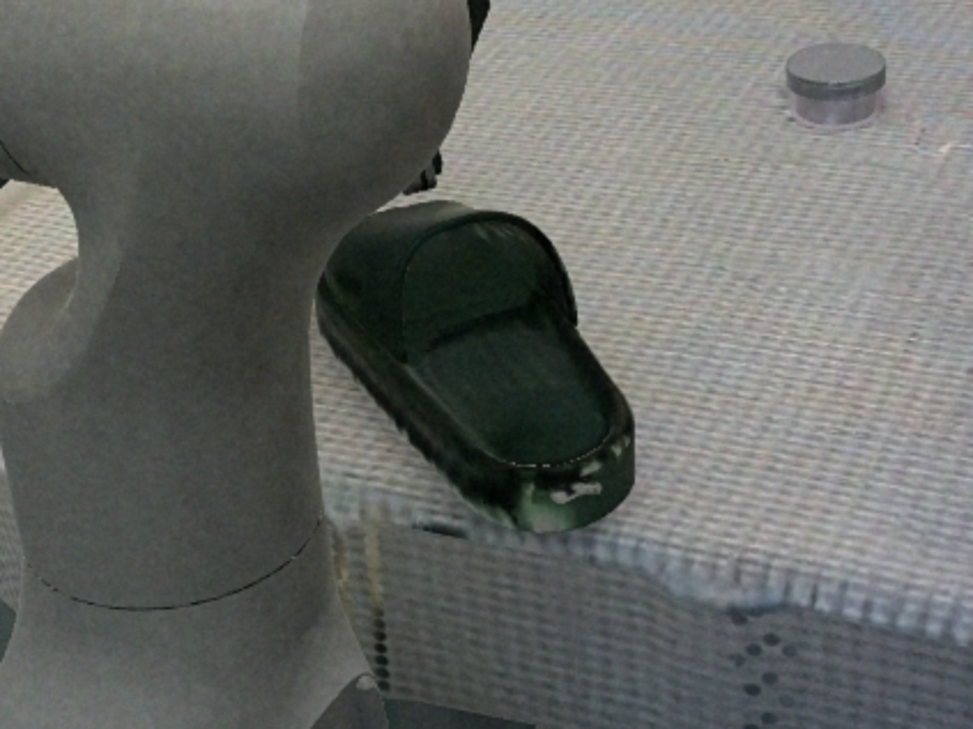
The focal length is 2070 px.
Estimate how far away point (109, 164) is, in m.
0.61
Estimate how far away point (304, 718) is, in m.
0.72
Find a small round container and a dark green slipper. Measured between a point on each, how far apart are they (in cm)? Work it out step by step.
Small round container: at (861, 116), depth ≈ 128.0 cm
Dark green slipper: at (530, 385), depth ≈ 101.8 cm
Offset in the image plane ≈ 28.1 cm
Depth offset = 128.0 - 101.8 = 26.2 cm
Total distance = √(offset in the image plane² + depth offset²) = √(28.1² + 26.2²) = 38.4 cm
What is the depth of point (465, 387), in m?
1.02
